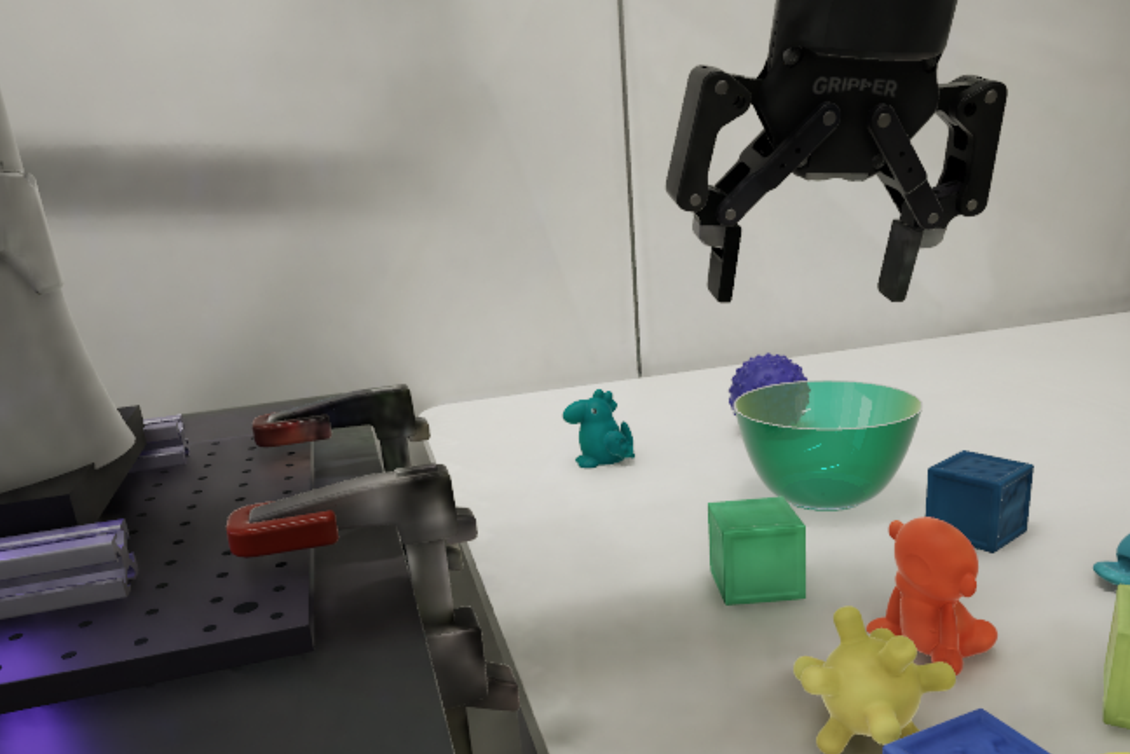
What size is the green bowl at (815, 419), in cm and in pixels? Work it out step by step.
Real size ≈ 12.7 cm
Edge pixels: (745, 445), (909, 445)
Size in pixels = 909 − 745 = 164 px
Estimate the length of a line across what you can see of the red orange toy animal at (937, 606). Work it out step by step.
Real size ≈ 7.7 cm
Edge pixels: (927, 654), (954, 527)
Size in pixels = √((954 − 927)² + (654 − 527)²) = 130 px
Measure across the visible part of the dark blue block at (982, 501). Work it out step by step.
Real size ≈ 7.5 cm
Edge pixels: (926, 495), (1028, 507)
Size in pixels = √((1028 − 926)² + (507 − 495)²) = 103 px
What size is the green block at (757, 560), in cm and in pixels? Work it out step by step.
Real size ≈ 7.3 cm
Edge pixels: (753, 499), (761, 602)
Size in pixels = √((761 − 753)² + (602 − 499)²) = 103 px
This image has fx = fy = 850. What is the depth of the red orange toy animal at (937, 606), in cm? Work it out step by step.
Depth = focal length × real size / size in pixels = 850 × 7.7 / 130 = 50.3 cm
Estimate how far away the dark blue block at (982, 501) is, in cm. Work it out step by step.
Depth = focal length × real size / size in pixels = 850 × 7.5 / 103 = 61.9 cm
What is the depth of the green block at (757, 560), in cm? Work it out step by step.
Depth = focal length × real size / size in pixels = 850 × 7.3 / 103 = 60.2 cm
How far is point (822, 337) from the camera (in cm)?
125.4
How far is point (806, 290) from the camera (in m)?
1.224
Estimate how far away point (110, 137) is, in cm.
94.5
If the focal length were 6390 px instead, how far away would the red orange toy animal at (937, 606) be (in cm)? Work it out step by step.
Depth = focal length × real size / size in pixels = 6390 × 7.7 / 130 = 378.5 cm
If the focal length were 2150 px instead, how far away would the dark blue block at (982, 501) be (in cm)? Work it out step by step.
Depth = focal length × real size / size in pixels = 2150 × 7.5 / 103 = 156.6 cm
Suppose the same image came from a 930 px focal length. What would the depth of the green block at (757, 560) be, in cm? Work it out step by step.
Depth = focal length × real size / size in pixels = 930 × 7.3 / 103 = 65.9 cm
